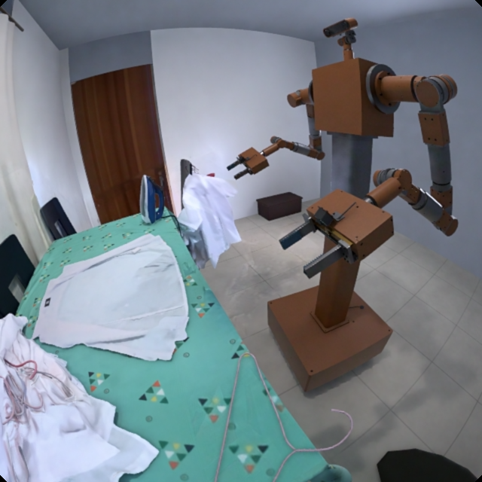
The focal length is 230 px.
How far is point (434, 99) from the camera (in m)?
0.337
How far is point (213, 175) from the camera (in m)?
1.691
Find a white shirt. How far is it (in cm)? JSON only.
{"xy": [119, 312], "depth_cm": 59.3}
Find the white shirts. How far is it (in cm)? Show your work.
Pixel: (203, 218)
Opposite edges: (205, 175), (211, 263)
Size in pixels = √((211 - 205)² + (263 - 175)²) = 88 px
True size ≈ 58.9 cm
Distance = focal length · true size / size in pixels = 230 · 58.9 / 88 = 153.9 cm
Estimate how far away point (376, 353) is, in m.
1.098
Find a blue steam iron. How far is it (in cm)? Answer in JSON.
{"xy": [150, 209], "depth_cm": 109.6}
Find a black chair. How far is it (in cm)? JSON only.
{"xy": [51, 210], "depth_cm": 123.8}
